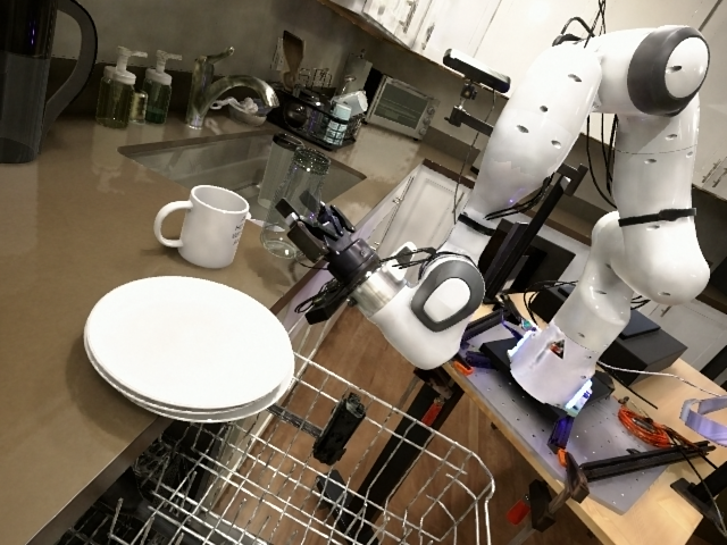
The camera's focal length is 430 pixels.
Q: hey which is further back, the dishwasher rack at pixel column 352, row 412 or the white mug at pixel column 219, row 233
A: The dishwasher rack.
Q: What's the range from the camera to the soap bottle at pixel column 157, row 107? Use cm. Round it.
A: Roughly 103 cm.
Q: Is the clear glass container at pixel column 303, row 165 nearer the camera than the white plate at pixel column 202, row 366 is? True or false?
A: False.
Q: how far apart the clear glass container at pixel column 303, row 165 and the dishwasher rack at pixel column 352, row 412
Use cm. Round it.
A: Roughly 43 cm.
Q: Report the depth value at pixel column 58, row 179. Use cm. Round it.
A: Roughly 66 cm.
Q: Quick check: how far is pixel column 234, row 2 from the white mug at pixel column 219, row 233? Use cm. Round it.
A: Roughly 98 cm.
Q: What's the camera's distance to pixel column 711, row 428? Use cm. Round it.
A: Roughly 83 cm.
